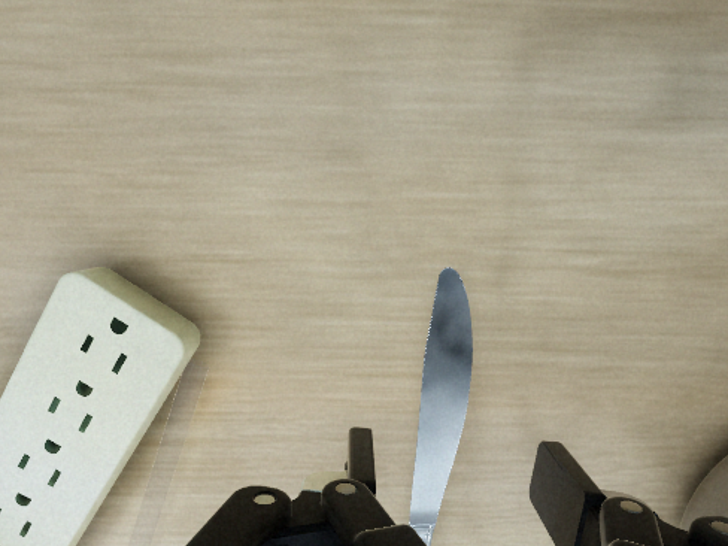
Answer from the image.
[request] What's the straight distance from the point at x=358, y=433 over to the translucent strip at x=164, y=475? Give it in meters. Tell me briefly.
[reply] That's roughly 0.109 m.
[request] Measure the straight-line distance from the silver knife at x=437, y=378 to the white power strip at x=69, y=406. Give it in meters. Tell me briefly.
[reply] About 0.144 m, straight-line.
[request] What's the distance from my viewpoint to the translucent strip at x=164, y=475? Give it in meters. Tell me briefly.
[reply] I'd say 0.203 m.
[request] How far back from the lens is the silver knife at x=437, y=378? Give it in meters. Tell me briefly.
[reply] It's roughly 0.203 m from the lens.
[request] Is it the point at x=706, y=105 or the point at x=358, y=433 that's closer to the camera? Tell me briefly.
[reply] The point at x=358, y=433.
